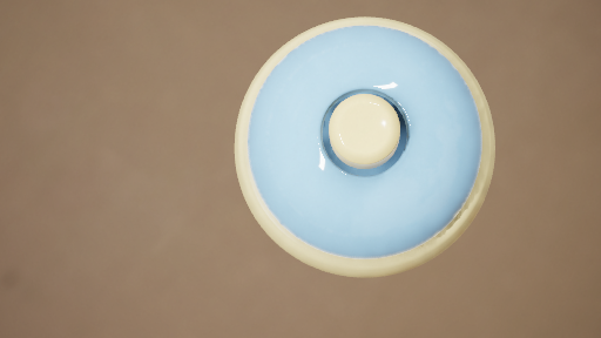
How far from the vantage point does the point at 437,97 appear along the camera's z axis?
1.812 ft

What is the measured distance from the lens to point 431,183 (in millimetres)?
550

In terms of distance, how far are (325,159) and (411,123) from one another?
2.3 centimetres

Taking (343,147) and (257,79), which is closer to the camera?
(343,147)

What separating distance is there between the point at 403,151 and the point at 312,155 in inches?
0.88

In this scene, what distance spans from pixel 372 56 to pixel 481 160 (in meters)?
0.04

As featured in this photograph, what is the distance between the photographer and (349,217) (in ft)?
1.81

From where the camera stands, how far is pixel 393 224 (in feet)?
1.81

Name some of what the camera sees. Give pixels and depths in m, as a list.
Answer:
- light blue disc [379,196]: 0.548 m

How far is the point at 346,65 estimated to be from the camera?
0.55 meters

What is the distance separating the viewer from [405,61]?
0.55 m

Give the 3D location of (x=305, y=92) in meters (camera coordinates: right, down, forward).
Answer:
(0.001, -0.019, 0.552)

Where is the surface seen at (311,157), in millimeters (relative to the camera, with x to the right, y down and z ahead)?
(3, -3, 549)

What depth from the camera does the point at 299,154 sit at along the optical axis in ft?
1.80

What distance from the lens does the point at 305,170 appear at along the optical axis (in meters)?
0.55
